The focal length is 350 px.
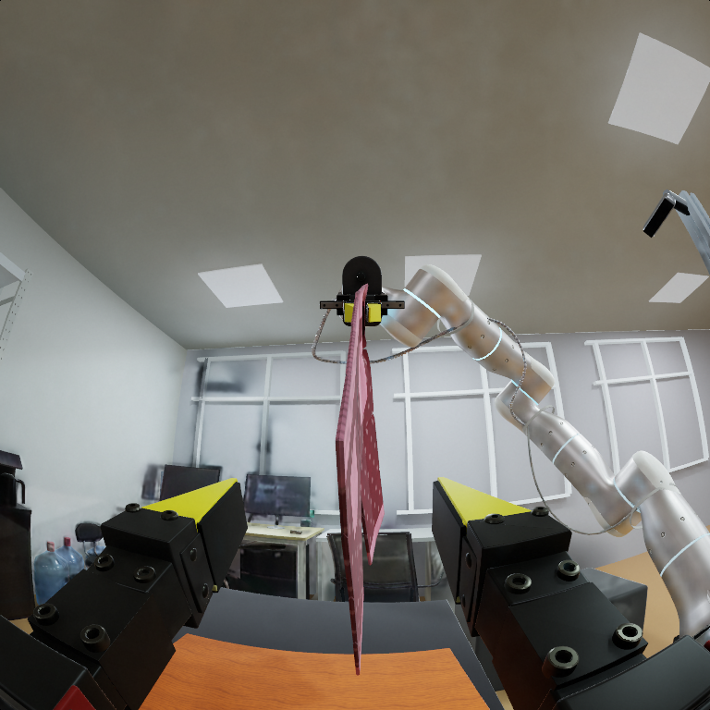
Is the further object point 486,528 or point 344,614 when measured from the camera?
point 344,614

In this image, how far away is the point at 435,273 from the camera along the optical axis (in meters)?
0.682

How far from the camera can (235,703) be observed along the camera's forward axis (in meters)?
0.212

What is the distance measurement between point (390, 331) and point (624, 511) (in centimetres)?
64.4

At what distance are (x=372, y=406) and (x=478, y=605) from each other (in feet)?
1.357

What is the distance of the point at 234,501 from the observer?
94 millimetres

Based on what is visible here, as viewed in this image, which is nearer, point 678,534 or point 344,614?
point 678,534

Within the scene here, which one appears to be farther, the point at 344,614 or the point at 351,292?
the point at 344,614

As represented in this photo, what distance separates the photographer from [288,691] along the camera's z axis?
0.823 ft

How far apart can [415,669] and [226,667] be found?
0.785 ft

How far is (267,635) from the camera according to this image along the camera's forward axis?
1.722ft

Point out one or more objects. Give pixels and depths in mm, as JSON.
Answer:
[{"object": "short trousers", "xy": [368, 501], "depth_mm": 410}]

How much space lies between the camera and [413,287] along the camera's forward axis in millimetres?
700

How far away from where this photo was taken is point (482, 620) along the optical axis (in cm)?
5.3

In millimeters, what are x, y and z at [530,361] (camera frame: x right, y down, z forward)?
(437, 15, 786)

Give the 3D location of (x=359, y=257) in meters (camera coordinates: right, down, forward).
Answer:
(0.007, -0.159, 0.547)

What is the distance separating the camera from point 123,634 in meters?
0.034

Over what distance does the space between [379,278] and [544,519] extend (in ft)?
1.699
